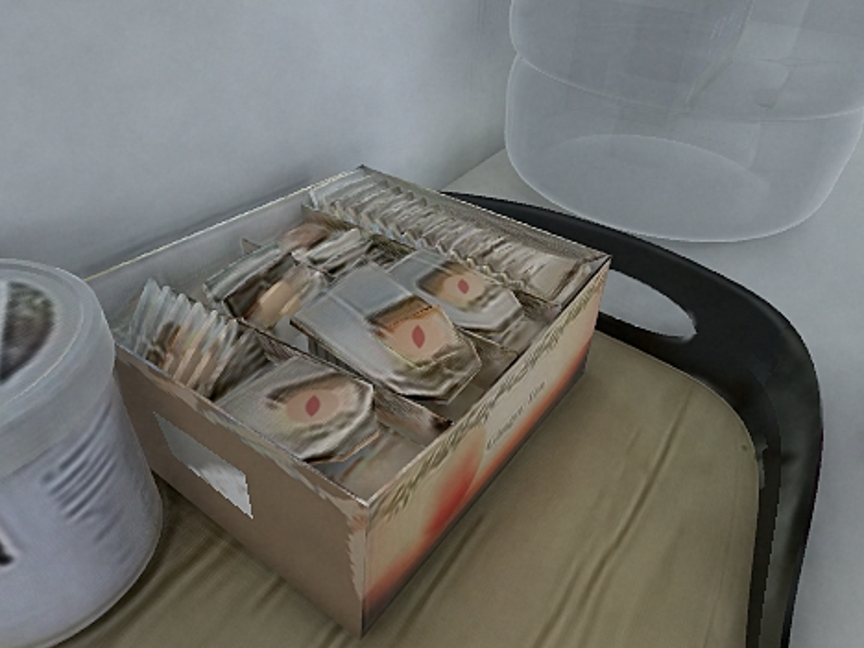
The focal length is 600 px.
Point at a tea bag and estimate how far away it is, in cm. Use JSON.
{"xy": [392, 346], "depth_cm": 20.8}
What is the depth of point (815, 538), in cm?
24.5
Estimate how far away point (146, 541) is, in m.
0.21
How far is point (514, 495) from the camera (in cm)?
24.6
